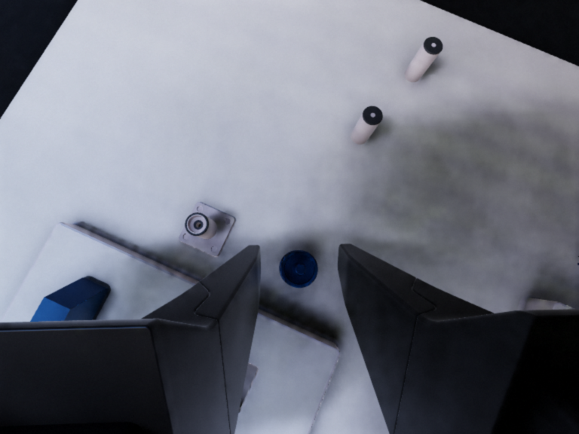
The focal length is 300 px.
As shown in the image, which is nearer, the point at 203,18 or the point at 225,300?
the point at 225,300

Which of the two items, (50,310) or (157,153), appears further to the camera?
(157,153)

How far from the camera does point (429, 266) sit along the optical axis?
12.3 cm

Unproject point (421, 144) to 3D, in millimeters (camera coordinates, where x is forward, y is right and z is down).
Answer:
(131, 58, -32)

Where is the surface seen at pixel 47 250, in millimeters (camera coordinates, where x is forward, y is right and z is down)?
(110, -89, 12)

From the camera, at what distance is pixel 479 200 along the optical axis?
12.8cm

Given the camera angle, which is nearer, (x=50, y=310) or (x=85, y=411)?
(x=85, y=411)

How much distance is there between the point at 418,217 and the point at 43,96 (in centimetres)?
16.9

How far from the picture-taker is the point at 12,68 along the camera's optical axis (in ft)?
0.449

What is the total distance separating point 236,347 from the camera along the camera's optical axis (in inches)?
2.76

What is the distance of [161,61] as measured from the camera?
0.435 ft

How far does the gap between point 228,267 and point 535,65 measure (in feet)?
0.546

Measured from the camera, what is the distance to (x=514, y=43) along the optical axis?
0.140 m

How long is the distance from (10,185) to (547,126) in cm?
23.3

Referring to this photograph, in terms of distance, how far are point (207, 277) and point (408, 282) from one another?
50 millimetres

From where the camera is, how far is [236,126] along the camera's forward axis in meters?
0.129

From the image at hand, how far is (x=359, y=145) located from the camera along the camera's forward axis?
0.130 metres
